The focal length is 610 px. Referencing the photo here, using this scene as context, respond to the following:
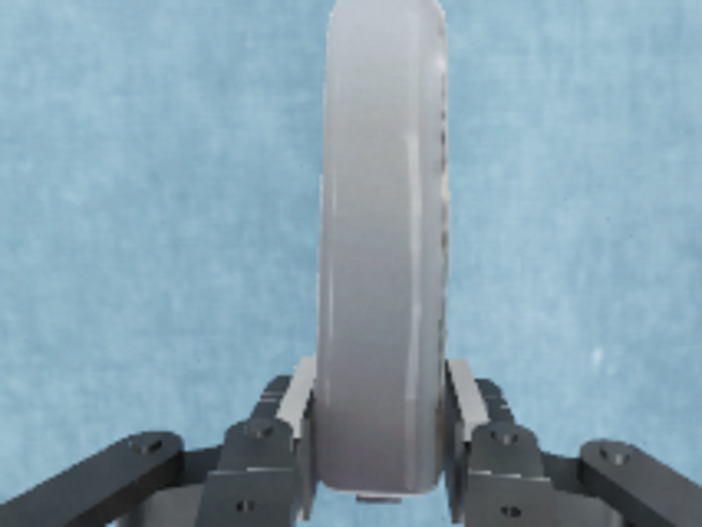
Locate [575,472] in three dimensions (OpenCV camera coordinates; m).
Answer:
(0.041, 0.037, 0.106)

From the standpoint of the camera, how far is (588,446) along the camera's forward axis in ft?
0.345

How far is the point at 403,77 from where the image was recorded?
0.130m

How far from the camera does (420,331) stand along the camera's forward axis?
0.404ft

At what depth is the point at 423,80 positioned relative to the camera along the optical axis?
13.0 cm

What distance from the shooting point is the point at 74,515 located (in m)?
0.089

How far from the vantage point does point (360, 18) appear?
0.133 metres

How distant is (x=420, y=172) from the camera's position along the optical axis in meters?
0.126

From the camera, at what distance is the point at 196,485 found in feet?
0.345

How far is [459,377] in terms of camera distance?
0.454ft
